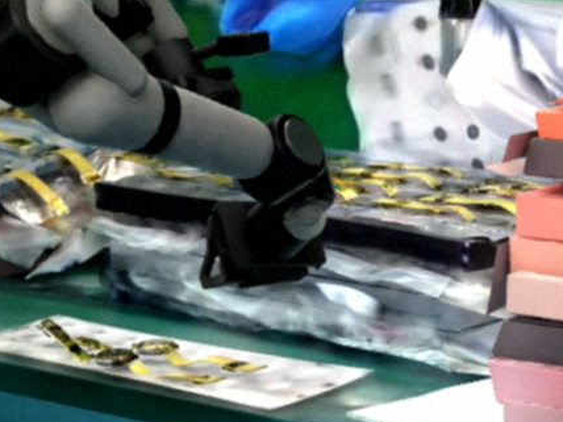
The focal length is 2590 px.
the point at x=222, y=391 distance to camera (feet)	8
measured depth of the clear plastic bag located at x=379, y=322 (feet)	8
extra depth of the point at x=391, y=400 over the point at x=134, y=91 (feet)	1
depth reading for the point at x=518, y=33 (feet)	9
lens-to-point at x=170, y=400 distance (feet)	8
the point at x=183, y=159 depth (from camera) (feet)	7
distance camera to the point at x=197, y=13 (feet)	10
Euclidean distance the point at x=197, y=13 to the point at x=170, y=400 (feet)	3
